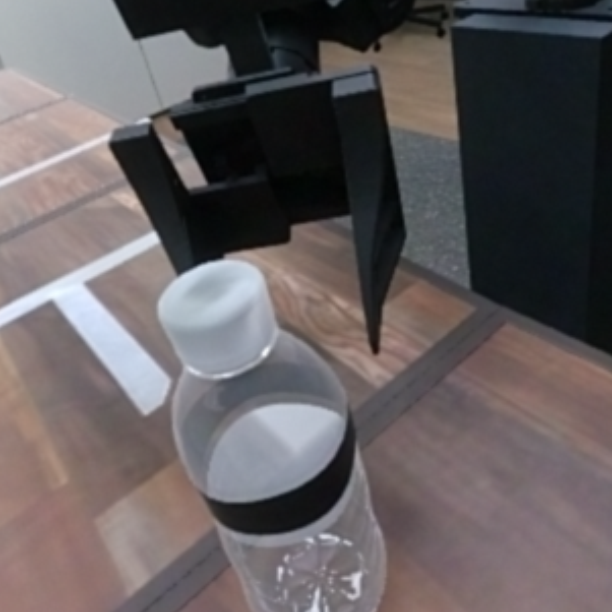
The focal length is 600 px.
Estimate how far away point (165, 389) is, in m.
0.381
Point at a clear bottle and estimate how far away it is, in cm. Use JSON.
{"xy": [277, 448], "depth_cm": 17.9}
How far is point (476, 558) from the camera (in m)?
0.258
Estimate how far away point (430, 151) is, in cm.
216.5
